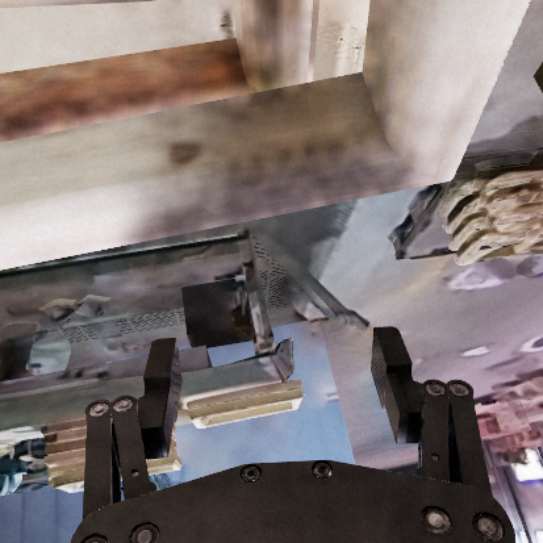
Give me the in-plane correction for aiming the gripper at the spot at pixel (153, 150). In cm, please. Answer in JSON. Count left and down as positive. Answer: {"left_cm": 4.0, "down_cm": -5.7}
How far ahead, along the approach direction, is the spot at pixel (153, 150) from the gripper fingers in cm? Answer in JSON. Answer: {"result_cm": 4.1}
